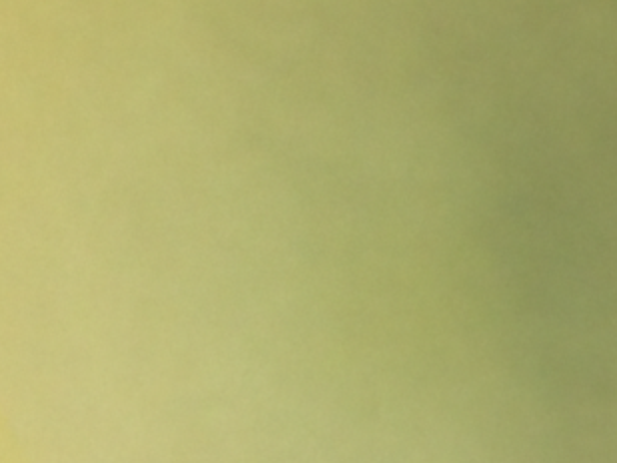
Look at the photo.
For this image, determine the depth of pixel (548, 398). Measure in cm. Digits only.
14.8
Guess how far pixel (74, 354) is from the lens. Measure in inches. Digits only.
7.7
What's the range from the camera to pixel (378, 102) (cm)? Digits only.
15.0
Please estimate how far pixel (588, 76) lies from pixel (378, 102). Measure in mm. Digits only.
27
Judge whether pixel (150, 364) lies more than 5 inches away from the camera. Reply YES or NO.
YES
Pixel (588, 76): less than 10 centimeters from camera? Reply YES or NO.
NO
